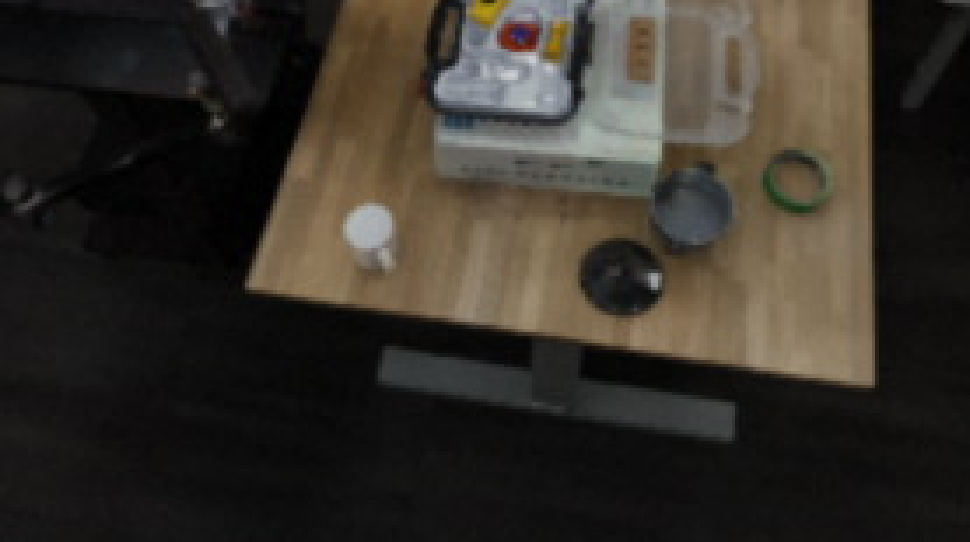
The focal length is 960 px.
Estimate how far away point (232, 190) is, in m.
2.028
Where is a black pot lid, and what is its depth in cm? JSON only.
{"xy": [625, 264], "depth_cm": 139.8}
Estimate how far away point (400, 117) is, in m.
1.567
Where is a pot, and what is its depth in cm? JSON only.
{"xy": [688, 218], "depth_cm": 146.0}
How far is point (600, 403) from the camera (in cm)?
201.2
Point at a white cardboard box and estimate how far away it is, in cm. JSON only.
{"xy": [569, 166], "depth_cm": 142.4}
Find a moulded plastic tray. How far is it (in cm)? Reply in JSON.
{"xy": [520, 82], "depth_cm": 141.7}
